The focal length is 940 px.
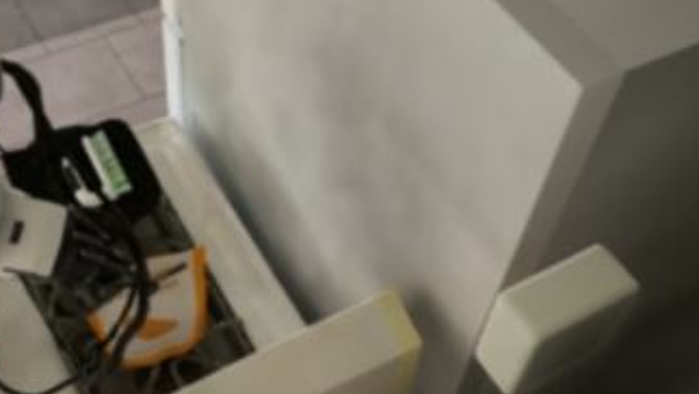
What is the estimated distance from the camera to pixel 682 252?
1015 mm

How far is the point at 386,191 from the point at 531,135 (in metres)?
0.263

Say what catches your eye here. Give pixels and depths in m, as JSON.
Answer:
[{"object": "brush", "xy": [109, 167], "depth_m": 1.151}]

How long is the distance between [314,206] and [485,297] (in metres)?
0.334

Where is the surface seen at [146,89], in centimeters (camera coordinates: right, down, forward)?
(-59.7, -31.5, 271.7)

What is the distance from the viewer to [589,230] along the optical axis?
0.828 m

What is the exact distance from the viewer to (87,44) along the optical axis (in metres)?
2.814

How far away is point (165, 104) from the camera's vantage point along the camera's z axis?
268.6 cm

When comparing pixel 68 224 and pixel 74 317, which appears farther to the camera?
pixel 74 317

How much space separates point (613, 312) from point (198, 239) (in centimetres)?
76.2

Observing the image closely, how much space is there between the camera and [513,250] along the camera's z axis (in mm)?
773

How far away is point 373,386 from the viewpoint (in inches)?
36.50

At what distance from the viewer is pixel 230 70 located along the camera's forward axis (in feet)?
3.977

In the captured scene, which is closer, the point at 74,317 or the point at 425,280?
the point at 425,280

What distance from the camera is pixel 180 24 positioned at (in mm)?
1349

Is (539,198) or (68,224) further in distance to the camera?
(68,224)

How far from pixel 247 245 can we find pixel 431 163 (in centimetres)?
48.8

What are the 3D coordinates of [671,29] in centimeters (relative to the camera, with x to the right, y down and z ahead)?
(22.7, -11.8, 67.9)
